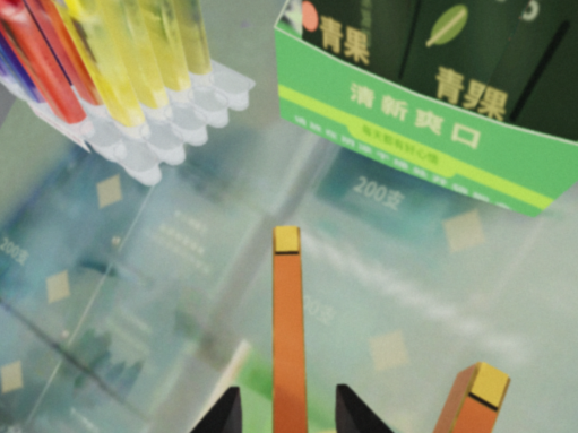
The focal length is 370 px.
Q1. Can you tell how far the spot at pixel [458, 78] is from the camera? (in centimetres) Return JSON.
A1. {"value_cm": 15.8}

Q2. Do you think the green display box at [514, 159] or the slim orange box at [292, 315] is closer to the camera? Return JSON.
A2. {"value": "slim orange box"}

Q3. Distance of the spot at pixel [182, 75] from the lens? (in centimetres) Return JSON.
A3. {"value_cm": 20.8}

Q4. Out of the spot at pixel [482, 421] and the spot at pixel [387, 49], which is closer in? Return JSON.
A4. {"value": "spot at pixel [482, 421]"}

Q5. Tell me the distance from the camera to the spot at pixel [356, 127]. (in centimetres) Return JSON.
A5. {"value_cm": 19.0}

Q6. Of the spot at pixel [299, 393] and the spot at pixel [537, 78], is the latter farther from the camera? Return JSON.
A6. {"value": true}

